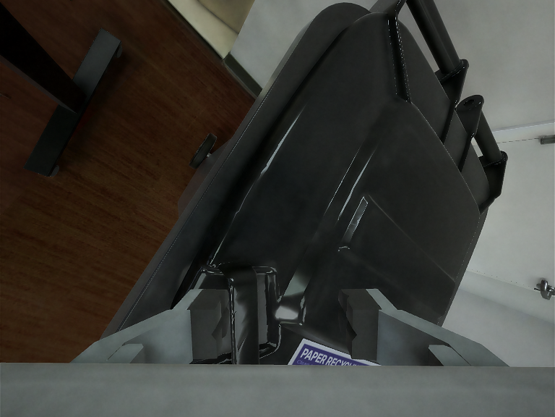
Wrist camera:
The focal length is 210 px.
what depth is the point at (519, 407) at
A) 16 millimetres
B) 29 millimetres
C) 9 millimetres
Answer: B)
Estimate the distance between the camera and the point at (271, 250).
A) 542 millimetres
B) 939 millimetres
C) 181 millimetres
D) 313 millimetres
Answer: C)
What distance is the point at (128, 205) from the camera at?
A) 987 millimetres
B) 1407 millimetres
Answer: A)
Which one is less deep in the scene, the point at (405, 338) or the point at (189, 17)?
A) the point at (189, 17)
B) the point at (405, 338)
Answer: B)
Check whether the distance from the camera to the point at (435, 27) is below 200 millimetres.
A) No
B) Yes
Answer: A)
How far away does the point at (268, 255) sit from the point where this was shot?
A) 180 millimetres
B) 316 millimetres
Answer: A)
